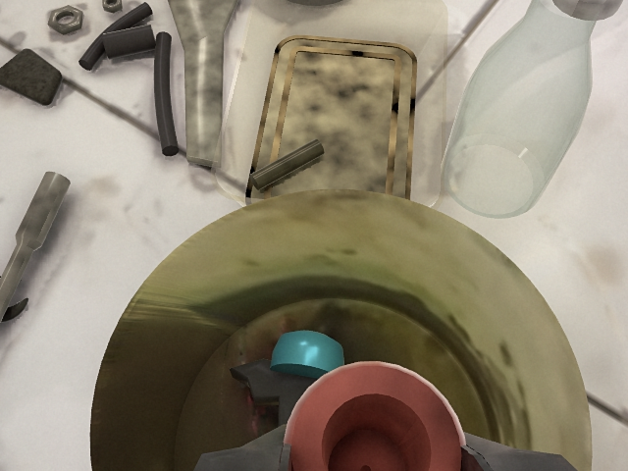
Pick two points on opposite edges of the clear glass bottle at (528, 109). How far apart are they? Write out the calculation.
Real span ≈ 5.6 cm
Edges: (463, 90), (581, 126)
Span in the image = sqrt((581 - 463)^2 + (126 - 90)^2) = 123 px
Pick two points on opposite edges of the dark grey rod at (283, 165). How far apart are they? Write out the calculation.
Real span ≈ 4.5 cm
Edges: (252, 183), (321, 145)
Span in the image = sqrt((321 - 252)^2 + (183 - 145)^2) = 79 px
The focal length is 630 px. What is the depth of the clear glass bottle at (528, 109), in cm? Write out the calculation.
Distance = focal length * real span / span in the image = 630 * 5.6 / 123 = 28.7 cm
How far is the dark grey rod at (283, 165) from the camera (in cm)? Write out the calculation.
Distance = focal length * real span / span in the image = 630 * 4.5 / 79 = 35.9 cm
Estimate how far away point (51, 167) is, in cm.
36.2
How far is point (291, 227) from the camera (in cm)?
26.3
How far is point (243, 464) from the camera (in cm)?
8.5
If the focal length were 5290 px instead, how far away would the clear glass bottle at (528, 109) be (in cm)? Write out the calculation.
Distance = focal length * real span / span in the image = 5290 * 5.6 / 123 = 240.8 cm
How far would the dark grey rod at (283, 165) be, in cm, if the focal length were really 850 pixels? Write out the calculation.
Distance = focal length * real span / span in the image = 850 * 4.5 / 79 = 48.4 cm
